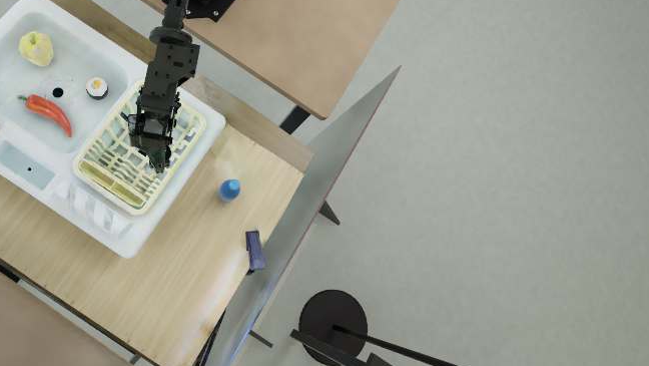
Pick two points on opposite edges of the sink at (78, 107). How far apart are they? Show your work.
Physical size ≈ 26.1 cm
Endpoints: (24, 189), (119, 46)
Apparent size = sqrt((119 - 24)^2 + (189 - 46)^2) = 172 px
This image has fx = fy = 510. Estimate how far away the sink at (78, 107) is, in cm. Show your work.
Distance = focal length * physical size / apparent size = 510 * 26.1 / 172 = 77.4 cm
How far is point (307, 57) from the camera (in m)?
1.00
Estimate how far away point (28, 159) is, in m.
0.78
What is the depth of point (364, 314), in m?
1.57
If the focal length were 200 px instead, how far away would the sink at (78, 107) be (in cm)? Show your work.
Distance = focal length * physical size / apparent size = 200 * 26.1 / 172 = 30.3 cm
